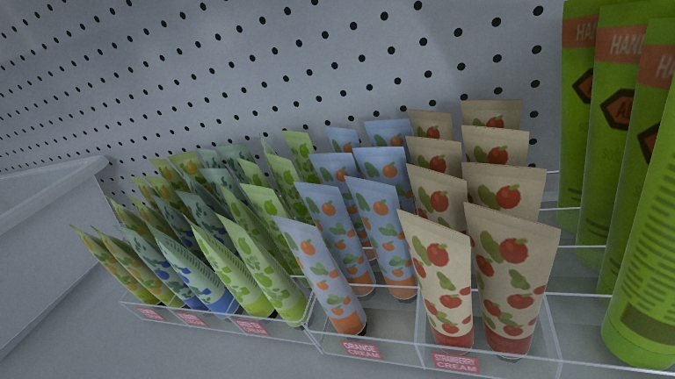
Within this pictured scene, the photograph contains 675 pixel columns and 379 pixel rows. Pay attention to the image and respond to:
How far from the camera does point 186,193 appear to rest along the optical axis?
0.231 meters

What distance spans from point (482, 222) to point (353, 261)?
0.332ft

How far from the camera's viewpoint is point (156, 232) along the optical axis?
0.706 ft

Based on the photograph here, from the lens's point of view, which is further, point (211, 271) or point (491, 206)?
point (211, 271)

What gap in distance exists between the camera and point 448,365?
179 mm

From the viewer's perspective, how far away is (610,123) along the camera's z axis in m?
0.152

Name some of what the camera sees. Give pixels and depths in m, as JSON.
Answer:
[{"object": "orange cream tube", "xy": [320, 268], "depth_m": 0.172}, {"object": "strawberry print cream tube", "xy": [439, 277], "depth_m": 0.142}]

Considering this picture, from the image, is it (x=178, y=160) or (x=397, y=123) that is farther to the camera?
(x=178, y=160)

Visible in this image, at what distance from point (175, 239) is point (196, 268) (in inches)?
2.72

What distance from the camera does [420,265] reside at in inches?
5.88

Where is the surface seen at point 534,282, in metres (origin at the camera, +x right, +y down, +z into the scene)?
(0.084, 0.039, 0.128)

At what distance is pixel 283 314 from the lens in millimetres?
223

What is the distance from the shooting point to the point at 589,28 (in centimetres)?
15.8

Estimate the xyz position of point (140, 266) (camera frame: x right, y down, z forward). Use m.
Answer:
(-0.163, 0.064, 0.250)

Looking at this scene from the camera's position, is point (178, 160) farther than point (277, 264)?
Yes

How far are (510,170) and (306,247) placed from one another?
109 millimetres

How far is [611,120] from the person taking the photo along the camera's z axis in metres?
0.151

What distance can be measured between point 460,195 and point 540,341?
113mm
